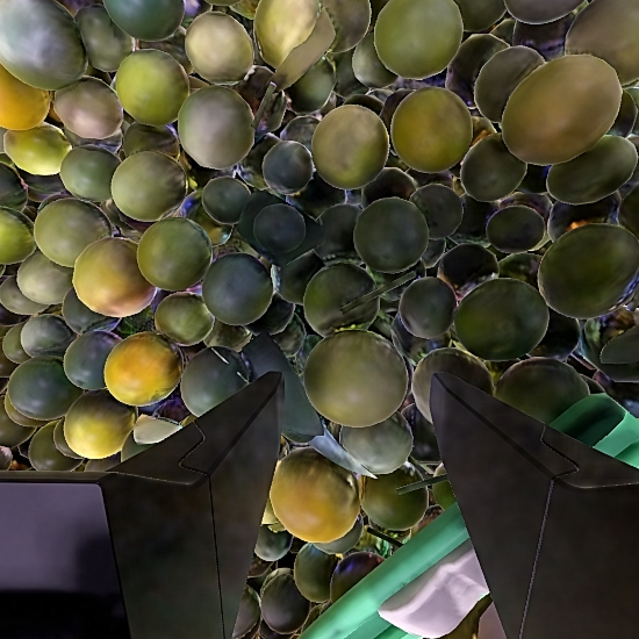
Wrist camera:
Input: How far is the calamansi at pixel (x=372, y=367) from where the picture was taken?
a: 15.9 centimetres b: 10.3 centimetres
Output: b: 10.3 centimetres
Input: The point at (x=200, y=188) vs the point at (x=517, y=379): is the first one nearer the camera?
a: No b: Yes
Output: a: No
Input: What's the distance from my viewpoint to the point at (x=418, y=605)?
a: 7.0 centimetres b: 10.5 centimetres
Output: b: 10.5 centimetres
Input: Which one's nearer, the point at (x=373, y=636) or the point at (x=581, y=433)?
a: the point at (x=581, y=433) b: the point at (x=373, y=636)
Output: a: the point at (x=581, y=433)
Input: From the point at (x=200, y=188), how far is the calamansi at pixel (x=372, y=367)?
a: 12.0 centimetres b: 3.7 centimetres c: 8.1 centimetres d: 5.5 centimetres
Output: c: 8.1 centimetres
